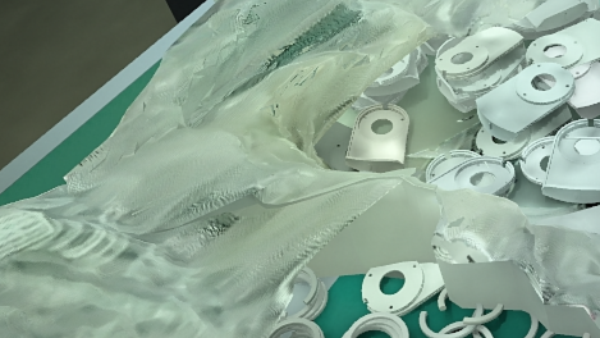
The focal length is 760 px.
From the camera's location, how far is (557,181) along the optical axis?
0.607 meters

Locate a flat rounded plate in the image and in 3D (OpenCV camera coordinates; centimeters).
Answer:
(511, 103), at (18.8, -5.9, 67.0)

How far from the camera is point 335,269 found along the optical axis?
62.2cm

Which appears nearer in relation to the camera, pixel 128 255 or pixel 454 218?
pixel 454 218

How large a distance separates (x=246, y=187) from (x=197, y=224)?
2.12 inches

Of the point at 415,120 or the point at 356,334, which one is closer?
the point at 356,334

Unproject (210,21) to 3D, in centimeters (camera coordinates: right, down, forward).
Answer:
(-8.0, -13.3, 69.1)

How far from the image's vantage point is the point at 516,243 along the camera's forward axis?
0.511 meters

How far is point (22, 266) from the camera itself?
56.3 centimetres

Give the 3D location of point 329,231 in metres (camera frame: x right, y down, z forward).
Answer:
(0.021, 0.045, 0.551)

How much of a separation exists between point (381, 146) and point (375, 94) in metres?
0.065

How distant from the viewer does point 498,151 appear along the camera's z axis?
0.660m

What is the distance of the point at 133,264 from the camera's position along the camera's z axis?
0.581 metres

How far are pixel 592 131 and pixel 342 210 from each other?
0.245m

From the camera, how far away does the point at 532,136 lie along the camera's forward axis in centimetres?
65.6

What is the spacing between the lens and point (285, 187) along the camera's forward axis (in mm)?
582

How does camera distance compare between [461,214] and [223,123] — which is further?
[223,123]

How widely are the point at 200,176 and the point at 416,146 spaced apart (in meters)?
0.211
